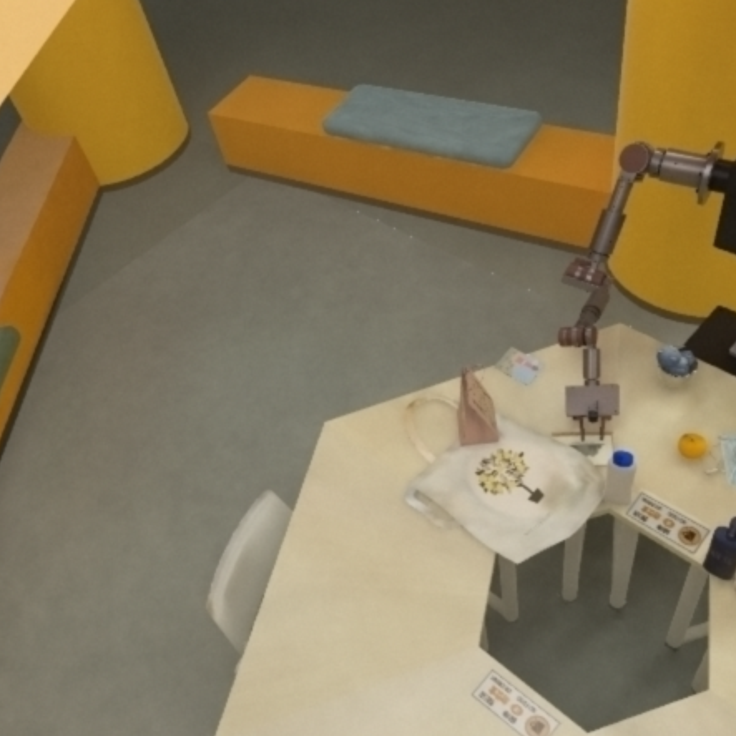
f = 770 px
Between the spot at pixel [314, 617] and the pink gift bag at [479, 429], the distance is 71 centimeters.
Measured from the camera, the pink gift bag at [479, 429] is 223 centimeters away.
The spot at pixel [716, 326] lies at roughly 289 centimeters from the camera.
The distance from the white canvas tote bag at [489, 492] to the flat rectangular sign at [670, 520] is 48 centimeters.
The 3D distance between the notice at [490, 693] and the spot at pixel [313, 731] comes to 44 centimeters.
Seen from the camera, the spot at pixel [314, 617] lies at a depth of 198 centimeters.
